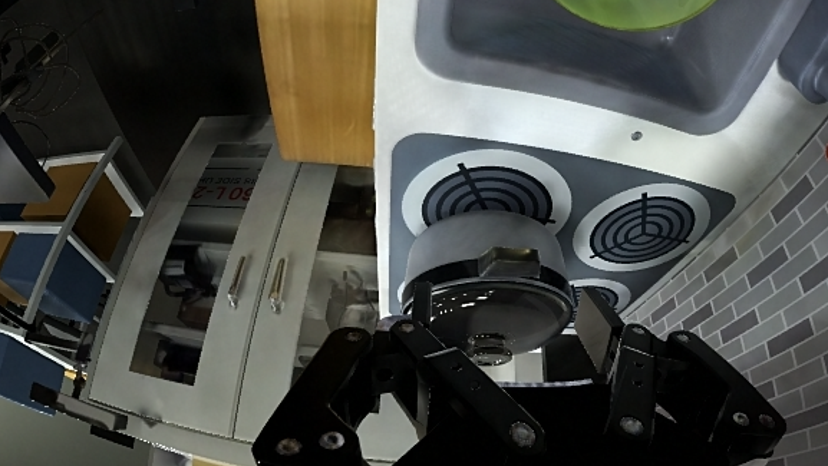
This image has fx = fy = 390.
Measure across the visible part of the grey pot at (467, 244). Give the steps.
True size ≈ 10.7 cm
Edge pixels: (407, 263), (563, 258)
Size in pixels = √((563 − 407)² + (263 − 258)²) = 156 px
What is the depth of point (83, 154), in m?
1.071
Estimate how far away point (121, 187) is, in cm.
125.9
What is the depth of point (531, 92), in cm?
17.2
